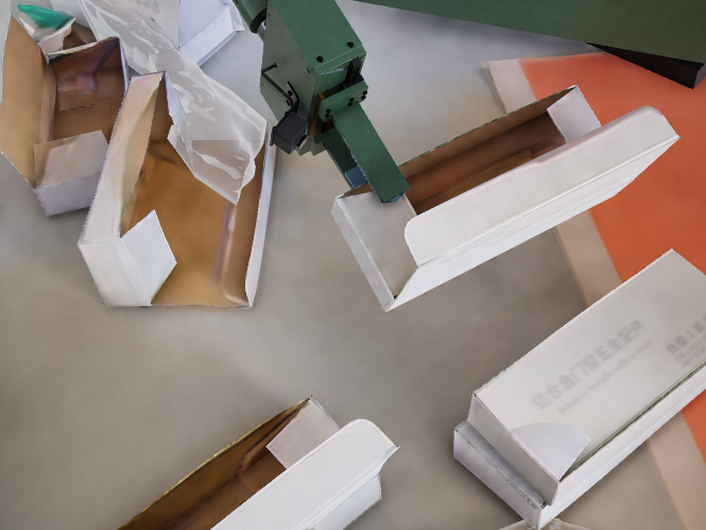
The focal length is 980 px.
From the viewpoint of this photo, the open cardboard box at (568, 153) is 67.1 centimeters away.
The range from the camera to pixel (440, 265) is 66.9 centimeters.
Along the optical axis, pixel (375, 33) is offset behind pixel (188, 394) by 30.1 centimeters.
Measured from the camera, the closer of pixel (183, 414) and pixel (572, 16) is pixel (183, 414).
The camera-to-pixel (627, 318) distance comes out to 75.7 centimeters.
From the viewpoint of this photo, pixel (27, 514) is 77.9 centimeters away.
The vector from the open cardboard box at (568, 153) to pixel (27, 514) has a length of 50.2 centimeters.
